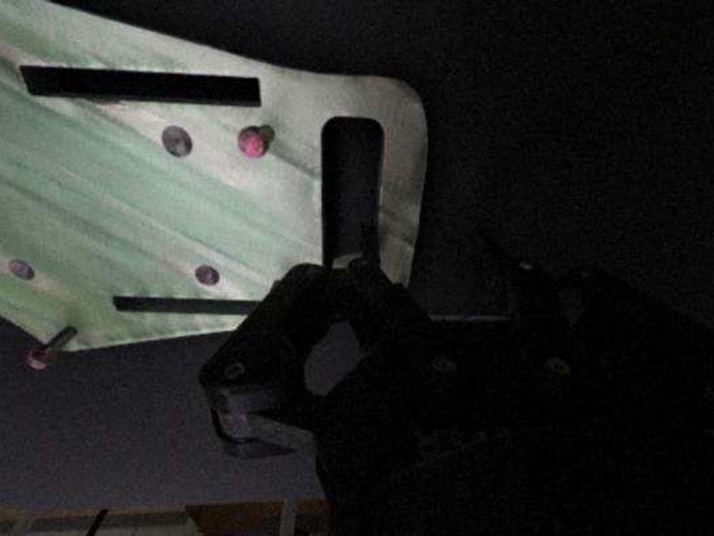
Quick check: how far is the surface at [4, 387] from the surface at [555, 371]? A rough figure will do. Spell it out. Fifteen inches
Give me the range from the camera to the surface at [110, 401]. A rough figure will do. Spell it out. Ten inches
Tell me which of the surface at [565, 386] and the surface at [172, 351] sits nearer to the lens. The surface at [565, 386]
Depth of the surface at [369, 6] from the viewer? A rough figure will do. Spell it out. Five inches
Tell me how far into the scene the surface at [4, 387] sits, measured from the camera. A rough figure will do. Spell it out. Ten inches
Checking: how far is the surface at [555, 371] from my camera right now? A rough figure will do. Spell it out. Three inches
